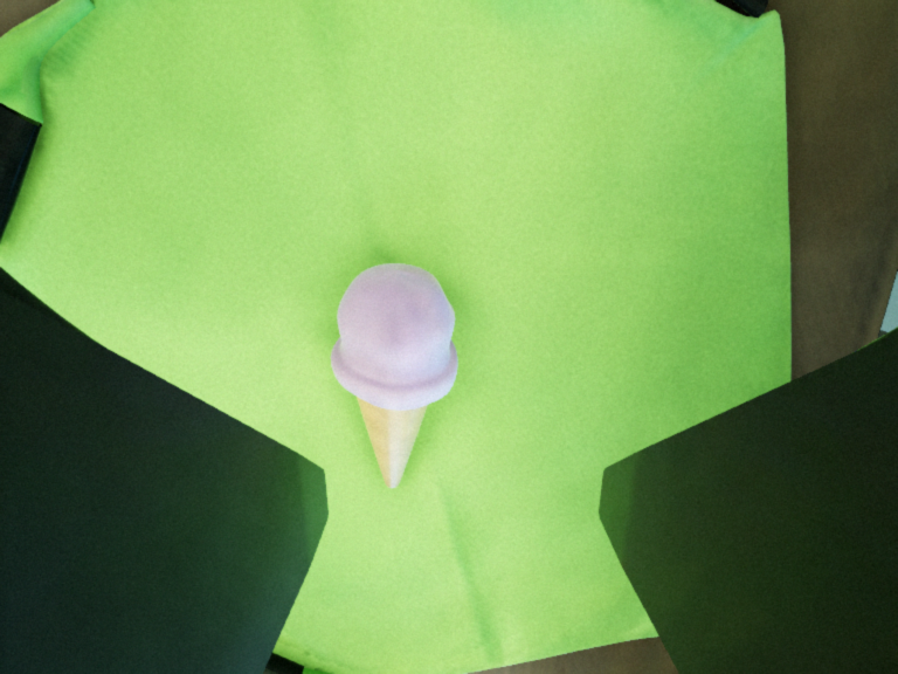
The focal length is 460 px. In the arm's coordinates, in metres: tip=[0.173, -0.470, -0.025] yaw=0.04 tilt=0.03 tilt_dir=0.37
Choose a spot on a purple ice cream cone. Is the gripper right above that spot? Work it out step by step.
Purple ice cream cone: at (384, 334)
Spot straight below the gripper: (453, 383)
Gap right in the picture ≈ -0.019 m
Gap up in the picture ≈ 0.023 m
Picture right, in the arm's axes = (cos(yaw), sin(yaw)) = (cos(0.04), sin(0.04)) = (0.999, 0.040)
Picture up, in the arm's axes = (-sin(yaw), cos(yaw)) = (-0.040, 0.999)
Move = gap right × picture right + gap up × picture up = -0.019 × (0.999, 0.040) + 0.023 × (-0.040, 0.999) = (-0.020, 0.022) m
New position = tip + move = (0.173, -0.470) + (-0.020, 0.022) = (0.153, -0.448) m
Distance to move = √((-0.020)² + 0.022²) = 0.030 m
Lined up (within 0.02 m)? 0.030 ≥ 0.02, so no
